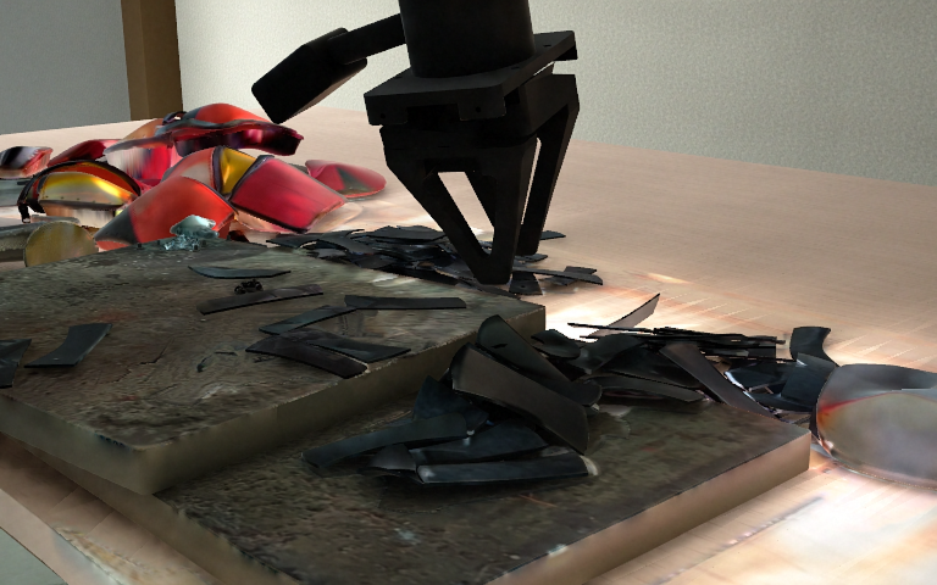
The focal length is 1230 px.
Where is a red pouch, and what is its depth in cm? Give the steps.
Location: (223, 116)
Endpoints: (157, 130), (291, 128)
Apparent size = sqrt((291 - 157)^2 + (130 - 128)^2) = 134 px
Real size ≈ 10.8 cm
Depth = focal length * real size / apparent size = 1230 * 10.8 / 134 = 99.1 cm
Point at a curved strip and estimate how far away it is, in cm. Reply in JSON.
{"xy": [208, 272], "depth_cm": 64.5}
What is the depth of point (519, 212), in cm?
54.6
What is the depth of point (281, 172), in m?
0.925
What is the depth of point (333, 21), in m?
2.352
